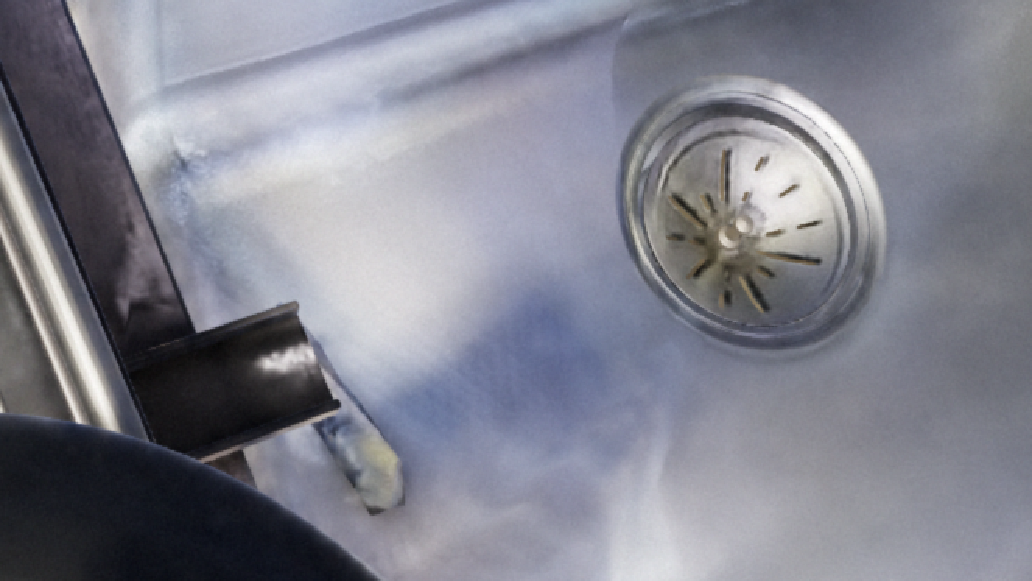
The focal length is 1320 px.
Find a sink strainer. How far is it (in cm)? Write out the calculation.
Pixel: (768, 223)
Endpoints: (667, 141), (826, 301)
Size in pixels = √((826 − 667)² + (301 − 141)²) = 226 px
Real size ≈ 9.7 cm
Depth = focal length × real size / size in pixels = 1320 × 9.7 / 226 = 56.7 cm
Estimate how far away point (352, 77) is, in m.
0.504
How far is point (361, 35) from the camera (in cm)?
48.4
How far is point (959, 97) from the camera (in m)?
0.594
